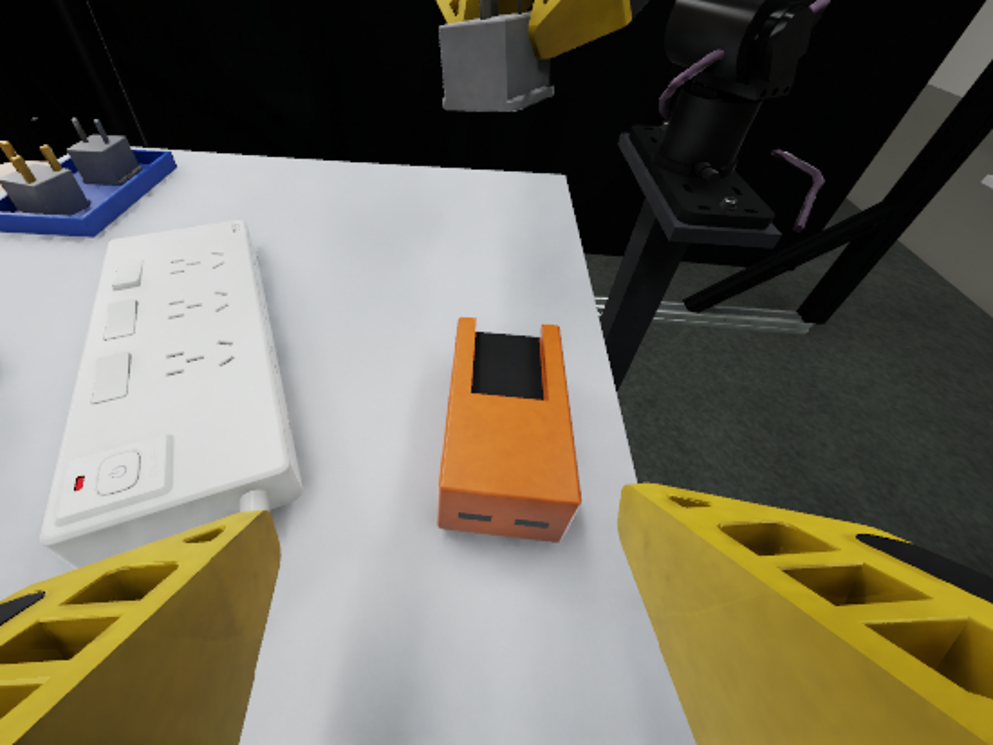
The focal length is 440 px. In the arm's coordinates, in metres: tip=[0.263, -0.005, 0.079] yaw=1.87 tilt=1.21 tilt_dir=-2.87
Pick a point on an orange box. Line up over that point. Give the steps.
Orange box: at (531, 426)
Spot straight below the gripper: (438, 630)
Gap right in the picture: about 0.041 m
Gap up in the picture: about 0.061 m
Picture right, in the arm's axes = (cos(yaw), sin(yaw)) = (cos(1.87), sin(1.87)) = (-0.295, 0.956)
Picture up, in the arm's axes = (-sin(yaw), cos(yaw)) = (-0.956, -0.295)
Move = gap right * picture right + gap up * picture up = 0.041 * (-0.295, 0.956) + 0.061 * (-0.956, -0.295) = (-0.070, 0.021) m
New position = tip + move = (0.263, -0.005) + (-0.070, 0.021) = (0.193, 0.016) m
Length of the move = sqrt((-0.070)^2 + 0.021^2) = 0.073 m
Lined up to begin with (within 0.02 m)? 0.073 >= 0.02, so no
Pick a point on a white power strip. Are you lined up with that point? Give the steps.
White power strip: at (145, 464)
Spot straight below the gripper: (438, 630)
Gap right in the picture: about -0.112 m
Gap up in the picture: about 0.055 m
Picture right, in the arm's axes = (cos(yaw), sin(yaw)) = (cos(1.87), sin(1.87)) = (-0.295, 0.956)
Picture up, in the arm's axes = (-sin(yaw), cos(yaw)) = (-0.956, -0.295)
Move = gap right * picture right + gap up * picture up = -0.112 * (-0.295, 0.956) + 0.055 * (-0.956, -0.295) = (-0.020, -0.123) m
New position = tip + move = (0.263, -0.005) + (-0.020, -0.123) = (0.243, -0.128) m
Length of the move = sqrt((-0.020)^2 + (-0.123)^2) = 0.125 m
Lined up (within 0.02 m)? 0.125 >= 0.02, so no
